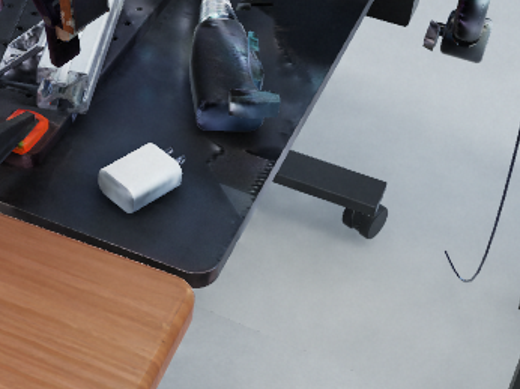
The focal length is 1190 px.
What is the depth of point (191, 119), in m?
0.936
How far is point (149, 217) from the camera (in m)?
0.843
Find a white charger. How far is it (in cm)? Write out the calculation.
Pixel: (142, 180)
Opposite edges: (107, 196), (172, 158)
Span in pixels = sqrt((172 - 107)^2 + (196 - 158)^2) = 75 px
Real span ≈ 5.4 cm
Depth = focal length * real span / span in pixels = 1190 * 5.4 / 75 = 85.7 cm
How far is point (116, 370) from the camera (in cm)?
70.9
